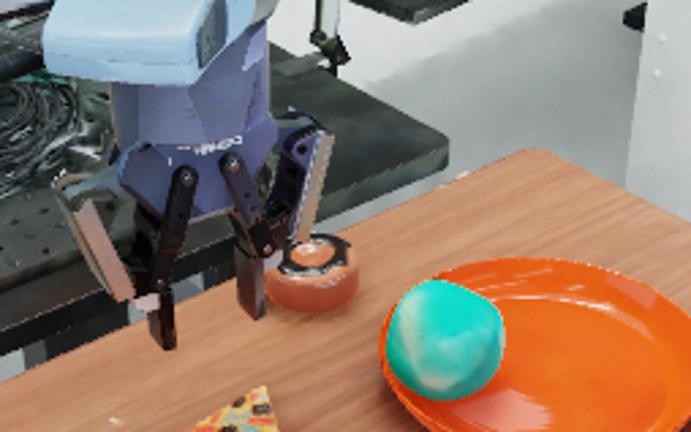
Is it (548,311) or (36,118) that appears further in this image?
(36,118)

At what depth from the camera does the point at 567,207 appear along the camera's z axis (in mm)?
965

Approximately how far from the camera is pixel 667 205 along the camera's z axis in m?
1.197

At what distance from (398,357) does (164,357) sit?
146mm

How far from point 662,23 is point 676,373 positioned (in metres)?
0.411

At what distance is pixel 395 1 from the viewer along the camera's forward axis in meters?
1.363

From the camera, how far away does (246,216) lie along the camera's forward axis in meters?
0.678

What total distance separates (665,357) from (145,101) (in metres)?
0.364

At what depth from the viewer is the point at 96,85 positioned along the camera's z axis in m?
1.140

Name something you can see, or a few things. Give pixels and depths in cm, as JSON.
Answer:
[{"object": "green ball toy", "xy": [458, 321], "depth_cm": 75.4}]

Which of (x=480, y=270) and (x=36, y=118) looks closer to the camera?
(x=480, y=270)

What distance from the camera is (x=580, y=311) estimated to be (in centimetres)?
85.9

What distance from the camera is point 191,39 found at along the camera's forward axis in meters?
0.544

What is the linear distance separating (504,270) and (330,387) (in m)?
0.144

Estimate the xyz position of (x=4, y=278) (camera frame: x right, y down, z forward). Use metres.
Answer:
(-0.235, 0.043, 0.954)

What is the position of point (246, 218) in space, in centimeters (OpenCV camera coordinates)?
(-4.8, 0.1, 67.9)

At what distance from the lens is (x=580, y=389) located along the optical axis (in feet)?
2.596
